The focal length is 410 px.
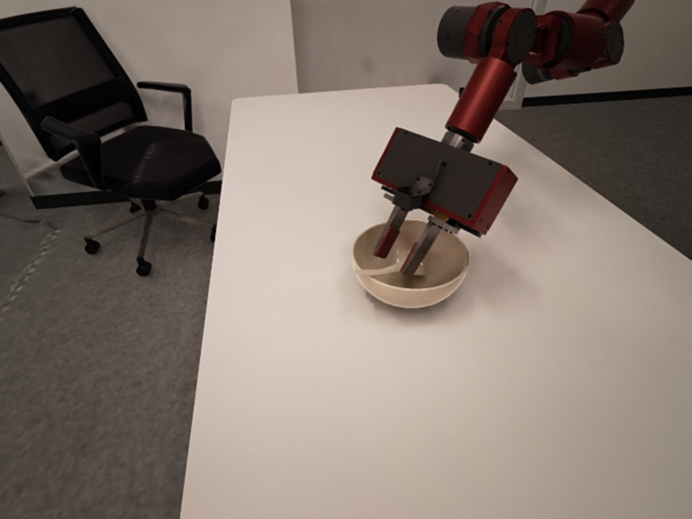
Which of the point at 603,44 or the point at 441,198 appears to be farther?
the point at 603,44

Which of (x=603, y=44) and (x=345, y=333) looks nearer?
(x=345, y=333)

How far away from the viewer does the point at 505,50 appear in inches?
17.88

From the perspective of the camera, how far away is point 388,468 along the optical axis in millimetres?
375

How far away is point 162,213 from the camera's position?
1.860 m

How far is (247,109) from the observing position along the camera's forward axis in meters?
1.203

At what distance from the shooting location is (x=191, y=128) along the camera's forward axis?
6.205 feet

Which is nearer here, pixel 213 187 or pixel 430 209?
pixel 430 209

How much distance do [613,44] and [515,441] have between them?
628mm

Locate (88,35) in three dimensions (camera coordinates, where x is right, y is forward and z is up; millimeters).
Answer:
(-1061, 1677, 923)

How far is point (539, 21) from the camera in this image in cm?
54.3

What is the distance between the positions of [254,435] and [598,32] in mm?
686

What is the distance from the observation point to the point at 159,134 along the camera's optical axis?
182.9cm

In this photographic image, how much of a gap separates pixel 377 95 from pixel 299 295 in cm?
94.3

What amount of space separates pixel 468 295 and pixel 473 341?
8.2 cm

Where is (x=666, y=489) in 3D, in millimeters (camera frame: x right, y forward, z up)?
(280, 356, -202)

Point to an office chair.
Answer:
(68, 111)

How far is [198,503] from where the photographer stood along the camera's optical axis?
35.4 centimetres
